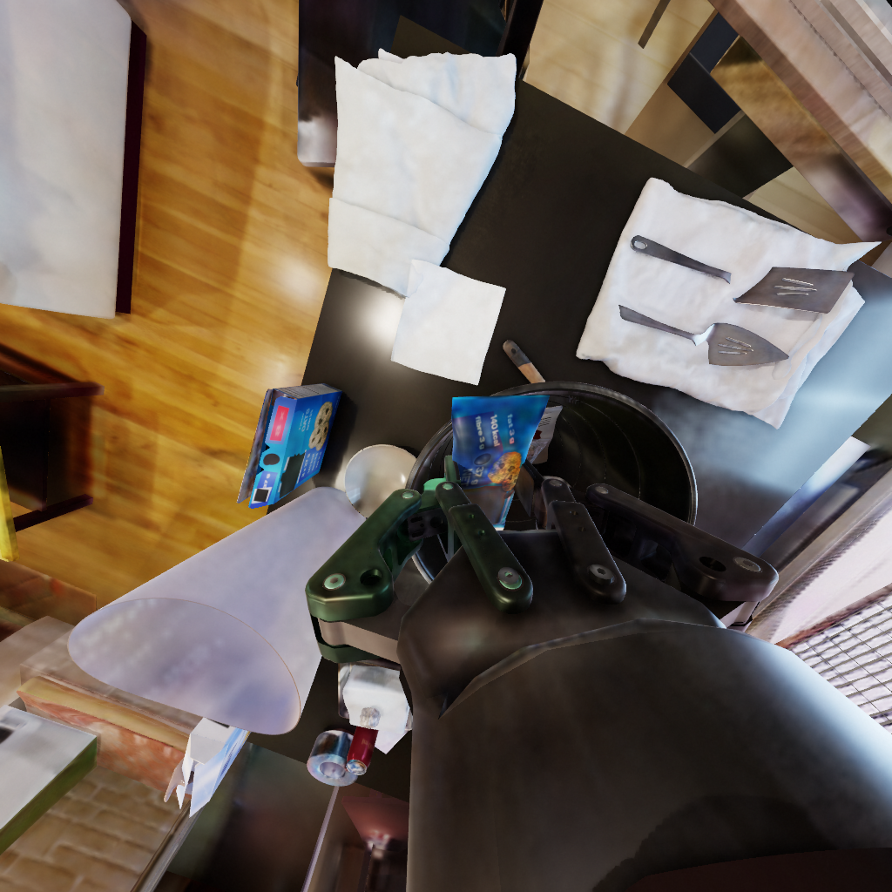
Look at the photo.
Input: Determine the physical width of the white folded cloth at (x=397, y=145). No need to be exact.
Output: About 23 centimeters
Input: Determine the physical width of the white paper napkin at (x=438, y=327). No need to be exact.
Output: About 16 centimeters
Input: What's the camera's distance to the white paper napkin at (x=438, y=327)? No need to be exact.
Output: About 47 centimeters
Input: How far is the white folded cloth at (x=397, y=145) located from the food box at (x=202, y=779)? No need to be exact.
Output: About 97 centimeters
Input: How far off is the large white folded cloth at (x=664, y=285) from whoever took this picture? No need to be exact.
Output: About 42 centimeters
